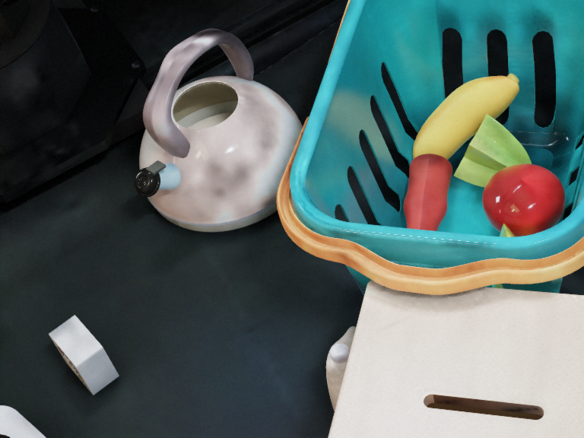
Between the surface at (142, 347) and the surface at (549, 248), the more distant from the lens is the surface at (142, 347).
From the camera, the small white block seen at (95, 367) is more distant than the surface at (493, 257) by 5.1 inches.
The nearer to the camera, of the surface at (214, 381) and the surface at (411, 306), is the surface at (411, 306).
Seen from the camera, the surface at (172, 220) lies at a depth of 33.3 inches.
The straight-line distance between the small white block seen at (95, 367) and the surface at (154, 134) is 6.3 inches.
